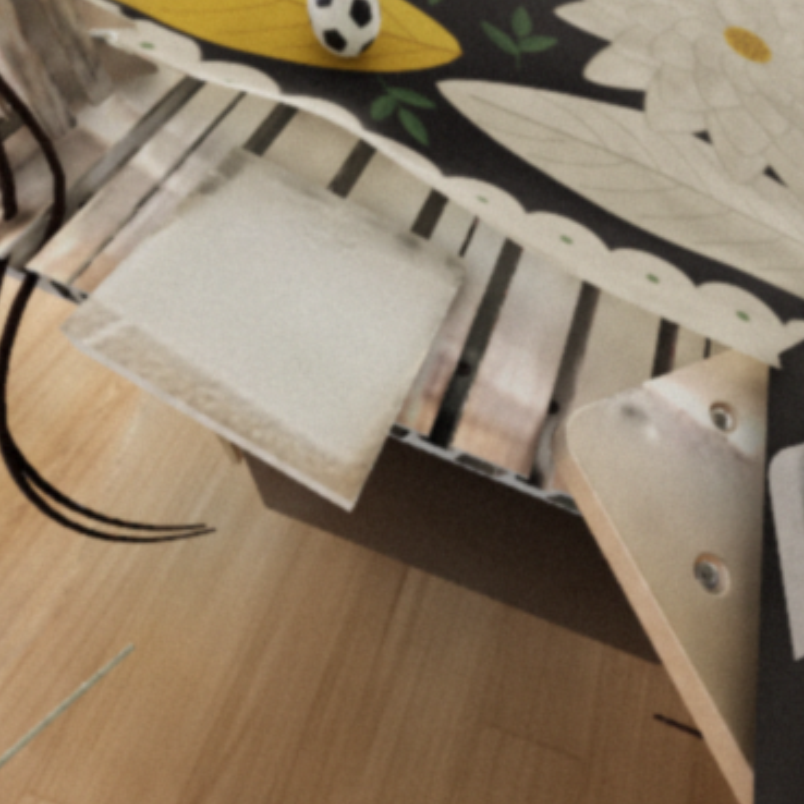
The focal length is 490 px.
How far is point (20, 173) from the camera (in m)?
0.18
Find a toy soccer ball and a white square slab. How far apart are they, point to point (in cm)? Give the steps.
Toy soccer ball: at (349, 14), depth ≈ 22.3 cm
White square slab: at (303, 354), depth ≈ 16.8 cm
Difference across the image ≈ 15.9 cm
Depth difference = 22.3 - 16.8 = 5.5 cm
Distance = √(difference across the image² + depth difference²) = √(15.9² + 5.5²) = 16.8 cm
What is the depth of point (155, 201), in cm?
19.1
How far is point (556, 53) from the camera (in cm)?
29.0
